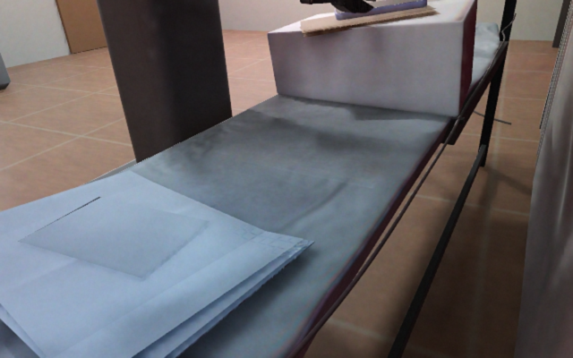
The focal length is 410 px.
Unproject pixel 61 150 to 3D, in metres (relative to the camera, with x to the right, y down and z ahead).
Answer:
(-1.014, -0.127, 1.838)

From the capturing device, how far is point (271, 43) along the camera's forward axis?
81.4 cm

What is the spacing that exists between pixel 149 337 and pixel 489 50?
45.61 inches

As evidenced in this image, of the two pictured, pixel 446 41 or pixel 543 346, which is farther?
pixel 446 41

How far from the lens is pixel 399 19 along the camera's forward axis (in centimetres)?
70.9

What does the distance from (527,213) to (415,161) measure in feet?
2.77

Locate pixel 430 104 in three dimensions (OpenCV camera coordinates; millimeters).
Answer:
(248, -129, 705)

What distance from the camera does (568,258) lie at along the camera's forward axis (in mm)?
565

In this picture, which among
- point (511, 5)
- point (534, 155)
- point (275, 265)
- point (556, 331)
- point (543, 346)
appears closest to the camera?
point (275, 265)

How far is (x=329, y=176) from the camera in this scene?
52.6 centimetres

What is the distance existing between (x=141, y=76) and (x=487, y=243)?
3.075 feet

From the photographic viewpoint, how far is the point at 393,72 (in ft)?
2.34

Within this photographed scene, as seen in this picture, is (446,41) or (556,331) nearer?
(556,331)

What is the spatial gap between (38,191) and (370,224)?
146.5 centimetres

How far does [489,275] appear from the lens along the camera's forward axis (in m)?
0.97

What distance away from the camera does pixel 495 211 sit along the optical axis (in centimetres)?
121.4

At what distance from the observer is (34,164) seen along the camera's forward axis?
1719mm
